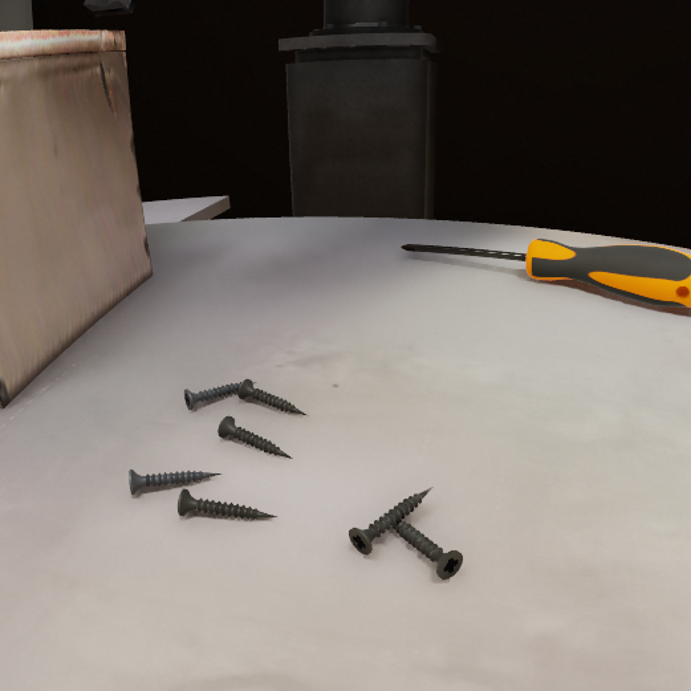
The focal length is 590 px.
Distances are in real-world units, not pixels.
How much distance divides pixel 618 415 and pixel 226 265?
240 millimetres

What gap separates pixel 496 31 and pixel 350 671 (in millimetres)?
2141

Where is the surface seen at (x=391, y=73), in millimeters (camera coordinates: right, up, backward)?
(43, 304, -613)

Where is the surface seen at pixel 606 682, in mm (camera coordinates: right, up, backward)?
(51, -65, -95)

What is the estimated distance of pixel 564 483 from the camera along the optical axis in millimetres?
152

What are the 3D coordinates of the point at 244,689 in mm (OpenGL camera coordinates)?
(-21, -66, -101)

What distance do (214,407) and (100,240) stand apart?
13.9 centimetres

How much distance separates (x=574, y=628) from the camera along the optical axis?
10.8 cm

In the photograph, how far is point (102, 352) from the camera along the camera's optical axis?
250 millimetres

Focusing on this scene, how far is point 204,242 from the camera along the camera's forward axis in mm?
403

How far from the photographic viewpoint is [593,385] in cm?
20.1

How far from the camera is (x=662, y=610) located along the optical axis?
4.29 inches

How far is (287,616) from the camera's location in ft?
0.39

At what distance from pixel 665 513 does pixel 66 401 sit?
0.21 m

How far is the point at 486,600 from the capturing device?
0.12 meters

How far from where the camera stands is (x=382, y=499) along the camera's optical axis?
0.496 ft

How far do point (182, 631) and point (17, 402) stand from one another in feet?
0.48
